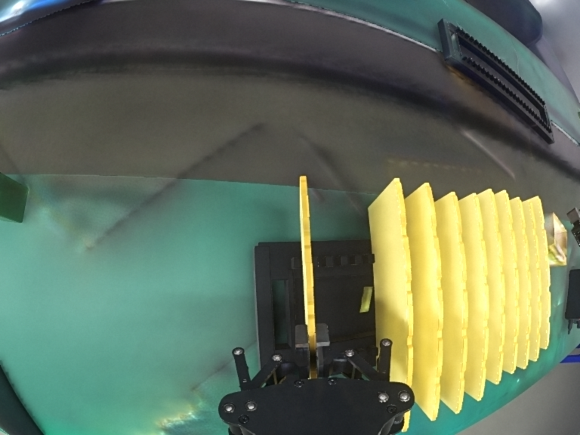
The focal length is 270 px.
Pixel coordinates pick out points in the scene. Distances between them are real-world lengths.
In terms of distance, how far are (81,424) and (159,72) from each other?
488mm

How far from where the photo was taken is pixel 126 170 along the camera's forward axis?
279mm

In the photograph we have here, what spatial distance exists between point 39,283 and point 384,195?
1.336ft

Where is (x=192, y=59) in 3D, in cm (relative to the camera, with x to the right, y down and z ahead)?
(-14.2, -22.9, 32.8)

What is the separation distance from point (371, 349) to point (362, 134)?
27.9 centimetres

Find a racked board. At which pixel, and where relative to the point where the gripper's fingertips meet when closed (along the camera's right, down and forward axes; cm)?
(311, 329), offset (-0.1, -0.8, -1.2)

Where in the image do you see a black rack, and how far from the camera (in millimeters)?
(455, 50), 441 millimeters

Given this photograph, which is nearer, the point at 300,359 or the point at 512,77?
the point at 300,359

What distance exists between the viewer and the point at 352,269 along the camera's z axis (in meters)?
0.289

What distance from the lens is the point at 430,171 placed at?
14.87 inches

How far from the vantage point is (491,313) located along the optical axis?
227mm

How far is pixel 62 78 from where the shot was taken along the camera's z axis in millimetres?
277

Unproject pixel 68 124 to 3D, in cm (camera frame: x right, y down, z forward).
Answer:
(-30.5, -12.7, 26.9)

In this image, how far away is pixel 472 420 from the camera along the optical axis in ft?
1.014

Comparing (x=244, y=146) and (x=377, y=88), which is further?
(x=377, y=88)

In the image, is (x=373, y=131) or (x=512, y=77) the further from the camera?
(x=512, y=77)

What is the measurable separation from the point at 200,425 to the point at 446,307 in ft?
0.987

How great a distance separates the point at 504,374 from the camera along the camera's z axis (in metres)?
0.342

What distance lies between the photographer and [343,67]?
0.383 meters
